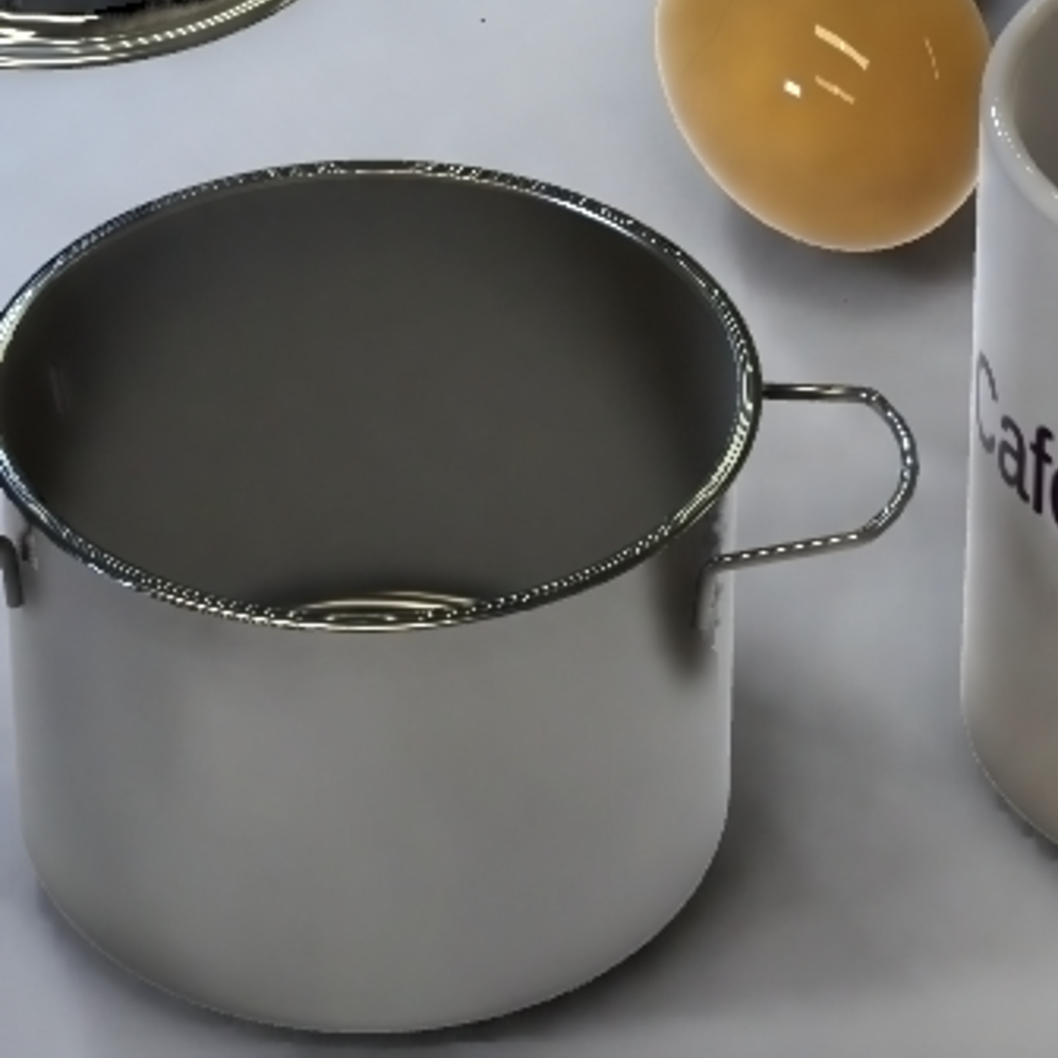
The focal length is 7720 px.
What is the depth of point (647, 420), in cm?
98.1
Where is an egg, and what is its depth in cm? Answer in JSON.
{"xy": [826, 127], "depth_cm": 105.4}
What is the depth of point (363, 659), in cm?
90.7
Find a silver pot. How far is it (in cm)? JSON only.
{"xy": [369, 763], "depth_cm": 91.6}
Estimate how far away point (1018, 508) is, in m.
0.96
